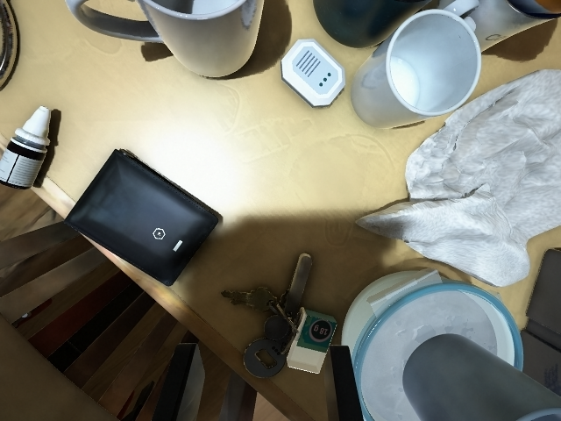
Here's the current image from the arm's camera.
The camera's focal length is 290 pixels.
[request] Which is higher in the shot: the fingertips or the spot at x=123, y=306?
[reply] The spot at x=123, y=306
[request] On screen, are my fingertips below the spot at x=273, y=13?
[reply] Yes
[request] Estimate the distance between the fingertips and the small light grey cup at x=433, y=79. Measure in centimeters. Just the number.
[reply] 28.6
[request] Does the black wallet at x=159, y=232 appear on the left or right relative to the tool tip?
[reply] left
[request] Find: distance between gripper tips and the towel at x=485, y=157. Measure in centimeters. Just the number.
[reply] 28.9
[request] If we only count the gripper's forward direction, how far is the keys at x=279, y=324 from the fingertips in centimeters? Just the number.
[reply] 13.6
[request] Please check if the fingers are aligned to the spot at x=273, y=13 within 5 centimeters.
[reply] No
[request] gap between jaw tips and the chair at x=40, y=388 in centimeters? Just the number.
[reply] 24.9
